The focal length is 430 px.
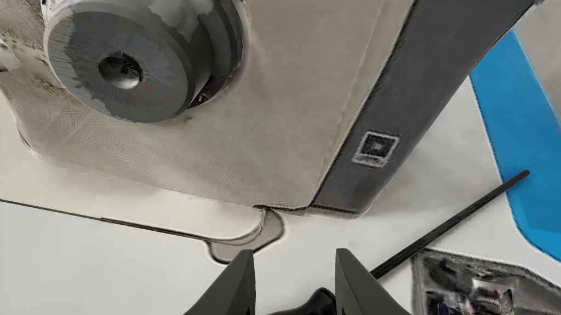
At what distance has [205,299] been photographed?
8.1 centimetres

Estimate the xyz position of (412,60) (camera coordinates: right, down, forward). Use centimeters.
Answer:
(4.7, -3.5, 15.4)

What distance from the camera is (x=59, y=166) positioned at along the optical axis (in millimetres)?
226

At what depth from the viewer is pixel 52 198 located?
21.3 cm

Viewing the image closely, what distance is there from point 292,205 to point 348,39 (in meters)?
0.103

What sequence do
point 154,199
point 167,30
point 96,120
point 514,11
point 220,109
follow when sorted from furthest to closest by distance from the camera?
point 154,199, point 96,120, point 220,109, point 514,11, point 167,30

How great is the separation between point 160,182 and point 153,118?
89mm

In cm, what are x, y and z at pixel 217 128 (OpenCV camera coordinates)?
(-2.7, -1.2, 18.3)

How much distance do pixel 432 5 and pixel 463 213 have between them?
141 millimetres

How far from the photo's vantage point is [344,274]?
91 mm

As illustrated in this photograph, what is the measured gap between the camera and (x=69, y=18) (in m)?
0.118

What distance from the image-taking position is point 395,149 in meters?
0.188

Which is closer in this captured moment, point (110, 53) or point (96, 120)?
point (110, 53)

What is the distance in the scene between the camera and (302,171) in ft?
0.669

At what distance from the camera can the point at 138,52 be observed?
0.406 ft

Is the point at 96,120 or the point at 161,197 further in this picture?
the point at 161,197

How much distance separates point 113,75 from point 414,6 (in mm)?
100

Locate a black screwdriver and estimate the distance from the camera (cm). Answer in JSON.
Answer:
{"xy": [435, 232], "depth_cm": 22.7}
